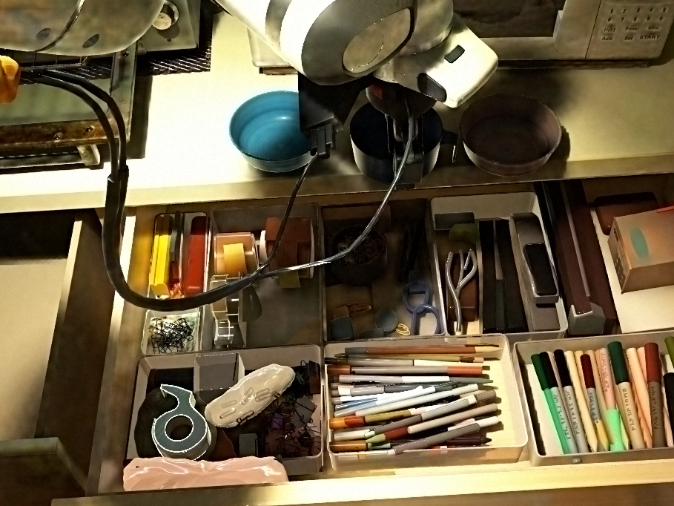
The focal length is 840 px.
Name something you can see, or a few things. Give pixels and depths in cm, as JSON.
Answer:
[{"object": "clear tape dispenser", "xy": [239, 309], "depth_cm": 104.7}, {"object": "reddish-brown pencil", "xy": [342, 355], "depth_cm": 103.5}]

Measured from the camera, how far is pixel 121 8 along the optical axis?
0.473m

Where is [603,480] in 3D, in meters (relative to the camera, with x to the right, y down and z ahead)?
(0.256, 0.218, 0.809)

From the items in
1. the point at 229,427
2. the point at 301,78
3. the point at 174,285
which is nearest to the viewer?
the point at 301,78

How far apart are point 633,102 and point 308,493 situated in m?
0.627

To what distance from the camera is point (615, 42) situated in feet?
3.417

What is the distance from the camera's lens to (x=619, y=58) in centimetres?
106.7

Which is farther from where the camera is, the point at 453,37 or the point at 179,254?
the point at 179,254

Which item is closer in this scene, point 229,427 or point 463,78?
point 463,78

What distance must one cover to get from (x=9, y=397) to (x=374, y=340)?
487mm

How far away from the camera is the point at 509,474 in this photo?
817mm

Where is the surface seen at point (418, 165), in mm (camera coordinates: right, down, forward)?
(80, -86, 825)

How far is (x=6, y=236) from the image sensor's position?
1.267 meters

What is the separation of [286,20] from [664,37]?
1.956ft

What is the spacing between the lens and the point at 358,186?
1.019 metres

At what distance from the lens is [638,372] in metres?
1.013

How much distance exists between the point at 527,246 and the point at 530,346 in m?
0.137

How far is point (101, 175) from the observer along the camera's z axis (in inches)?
40.10
